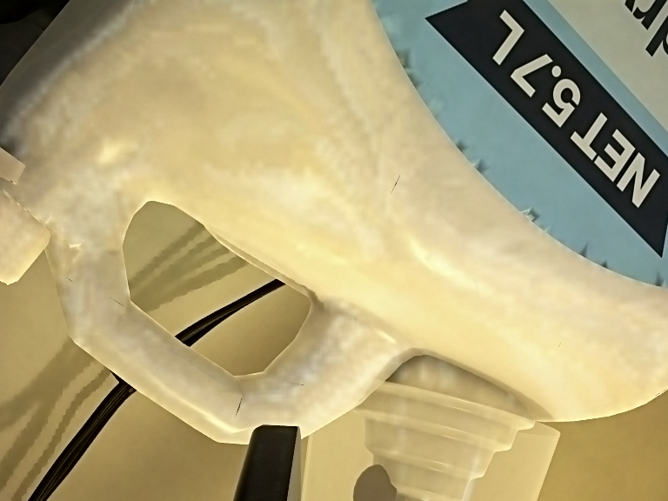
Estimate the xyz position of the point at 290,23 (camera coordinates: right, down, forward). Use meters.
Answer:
(-0.010, -0.053, 0.237)

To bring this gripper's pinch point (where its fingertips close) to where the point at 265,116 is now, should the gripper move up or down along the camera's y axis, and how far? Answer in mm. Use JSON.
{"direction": "up", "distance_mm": 66}

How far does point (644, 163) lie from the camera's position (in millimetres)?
272

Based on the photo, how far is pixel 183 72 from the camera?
0.250 meters

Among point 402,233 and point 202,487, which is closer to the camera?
point 402,233

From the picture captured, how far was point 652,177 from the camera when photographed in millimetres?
274

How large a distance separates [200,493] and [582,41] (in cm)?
36.9

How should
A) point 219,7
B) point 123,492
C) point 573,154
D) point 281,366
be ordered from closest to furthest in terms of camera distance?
point 219,7 < point 573,154 < point 281,366 < point 123,492

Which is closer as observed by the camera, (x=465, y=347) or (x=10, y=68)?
(x=465, y=347)

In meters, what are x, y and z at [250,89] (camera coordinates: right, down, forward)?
(-0.020, -0.039, 0.246)

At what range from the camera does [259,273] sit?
1.848ft

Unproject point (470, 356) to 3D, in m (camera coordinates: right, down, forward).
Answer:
(0.041, 0.032, 0.303)

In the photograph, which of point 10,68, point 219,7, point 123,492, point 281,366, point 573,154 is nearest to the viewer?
point 219,7

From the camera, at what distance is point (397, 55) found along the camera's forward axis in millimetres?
240

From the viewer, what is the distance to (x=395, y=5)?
238mm

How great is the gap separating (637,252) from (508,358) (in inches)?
1.94

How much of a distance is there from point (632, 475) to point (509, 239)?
1.422 feet

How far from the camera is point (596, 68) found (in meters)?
0.263

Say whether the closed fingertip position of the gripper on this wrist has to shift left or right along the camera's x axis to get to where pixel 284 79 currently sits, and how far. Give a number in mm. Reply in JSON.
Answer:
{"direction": "left", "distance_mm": 49}

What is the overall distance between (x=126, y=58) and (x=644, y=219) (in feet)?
0.472

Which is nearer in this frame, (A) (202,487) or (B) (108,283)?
(B) (108,283)

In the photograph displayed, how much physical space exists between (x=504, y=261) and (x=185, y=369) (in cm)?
9.9

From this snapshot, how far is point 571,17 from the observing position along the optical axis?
25.9 centimetres

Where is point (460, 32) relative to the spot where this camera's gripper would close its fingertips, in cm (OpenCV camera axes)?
(-0.6, -8.6, 8.2)

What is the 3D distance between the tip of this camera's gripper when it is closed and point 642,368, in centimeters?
13.4

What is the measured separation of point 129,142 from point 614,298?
0.449 feet

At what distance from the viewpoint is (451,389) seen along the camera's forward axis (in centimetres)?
31.6
